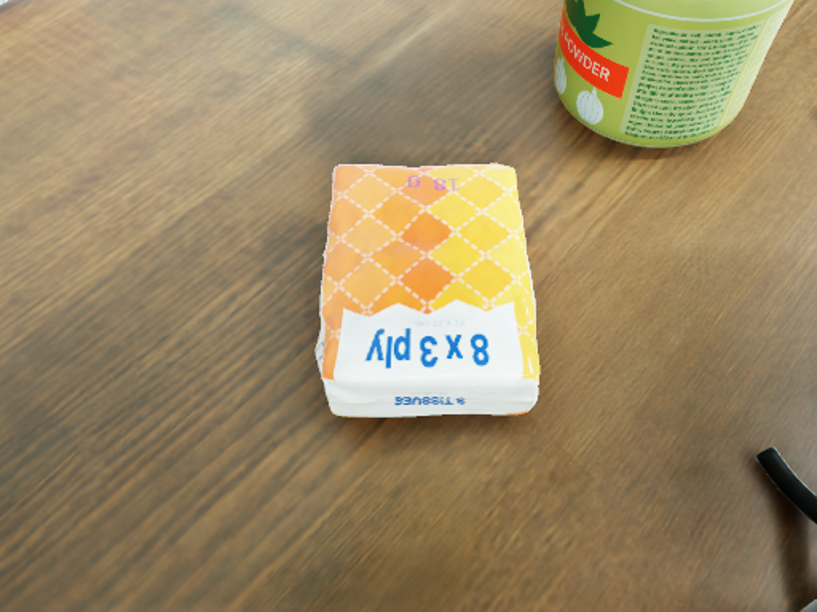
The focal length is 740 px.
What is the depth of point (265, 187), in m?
0.244
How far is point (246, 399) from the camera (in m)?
0.202
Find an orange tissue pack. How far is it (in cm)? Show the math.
Pixel: (394, 257)
Edges: (321, 290), (532, 290)
Span in the image = 532 - 321 = 211 px
Real span ≈ 5.4 cm
Distance = focal length · real span / span in the image = 740 · 5.4 / 211 = 18.9 cm
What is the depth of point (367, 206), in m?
0.204
